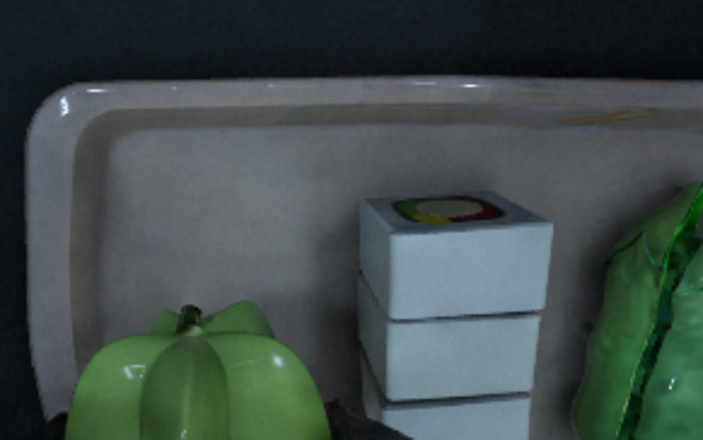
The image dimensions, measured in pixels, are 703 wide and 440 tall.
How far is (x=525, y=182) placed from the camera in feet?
0.579

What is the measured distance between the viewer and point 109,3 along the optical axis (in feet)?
0.478

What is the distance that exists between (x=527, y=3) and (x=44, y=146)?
0.428 ft

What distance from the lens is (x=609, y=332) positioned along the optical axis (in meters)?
0.176

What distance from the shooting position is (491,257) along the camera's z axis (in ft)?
0.459

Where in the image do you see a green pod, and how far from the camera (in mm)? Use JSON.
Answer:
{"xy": [607, 378], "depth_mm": 176}

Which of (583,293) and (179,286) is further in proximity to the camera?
(583,293)

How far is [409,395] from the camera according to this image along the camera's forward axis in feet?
0.479

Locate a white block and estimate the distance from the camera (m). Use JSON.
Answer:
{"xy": [474, 342], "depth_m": 0.145}

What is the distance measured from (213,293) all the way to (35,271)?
1.99 inches

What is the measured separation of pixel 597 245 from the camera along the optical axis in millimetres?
185

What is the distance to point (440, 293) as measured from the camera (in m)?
0.140

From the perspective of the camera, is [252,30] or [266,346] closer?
[266,346]

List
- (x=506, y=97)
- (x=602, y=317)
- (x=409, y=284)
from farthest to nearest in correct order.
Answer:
(x=602, y=317), (x=506, y=97), (x=409, y=284)

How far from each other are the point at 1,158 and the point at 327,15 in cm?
9.7

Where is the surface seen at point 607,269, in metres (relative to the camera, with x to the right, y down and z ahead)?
(0.074, 0.015, 0.188)

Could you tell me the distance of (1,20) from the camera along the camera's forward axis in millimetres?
141

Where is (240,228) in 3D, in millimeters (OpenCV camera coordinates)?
(-32, 2, 164)

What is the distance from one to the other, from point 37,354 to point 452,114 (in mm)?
134
